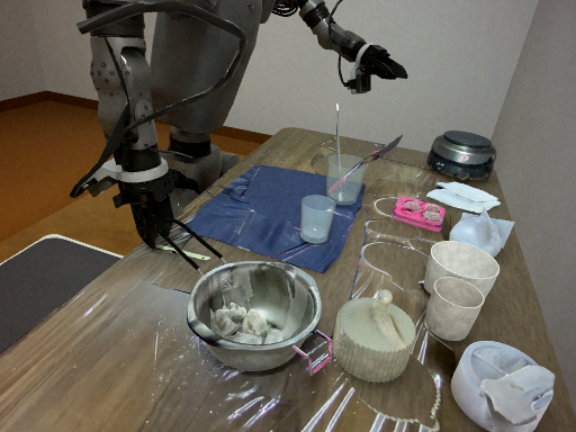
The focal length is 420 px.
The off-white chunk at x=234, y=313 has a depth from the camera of 456 mm.
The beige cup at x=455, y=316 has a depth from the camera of 465 mm.
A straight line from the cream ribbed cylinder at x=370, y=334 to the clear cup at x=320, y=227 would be 231 mm long.
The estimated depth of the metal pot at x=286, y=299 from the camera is 481 mm.
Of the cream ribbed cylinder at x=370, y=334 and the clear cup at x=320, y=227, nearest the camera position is the cream ribbed cylinder.
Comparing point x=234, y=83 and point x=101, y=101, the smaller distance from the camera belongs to point x=101, y=101.
